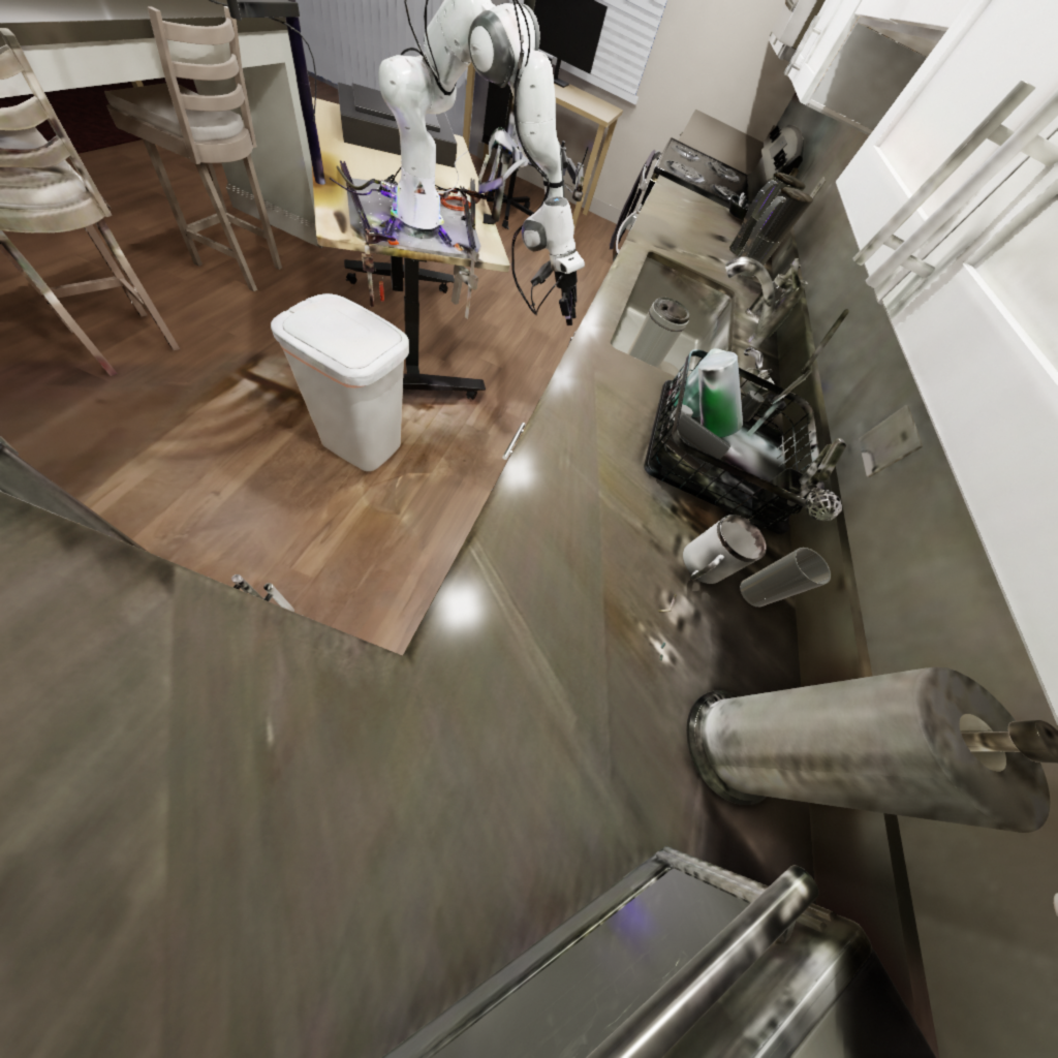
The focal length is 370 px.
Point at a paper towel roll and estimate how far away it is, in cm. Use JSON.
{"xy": [943, 744], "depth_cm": 30.2}
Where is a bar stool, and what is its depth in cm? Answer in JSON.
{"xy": [184, 112], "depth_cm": 147.9}
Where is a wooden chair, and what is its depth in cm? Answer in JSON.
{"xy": [48, 183], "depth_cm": 118.7}
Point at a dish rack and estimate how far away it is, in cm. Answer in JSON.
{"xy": [705, 458], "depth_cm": 71.0}
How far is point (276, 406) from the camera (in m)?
1.753
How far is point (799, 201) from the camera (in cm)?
130.7
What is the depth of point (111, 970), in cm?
33.0
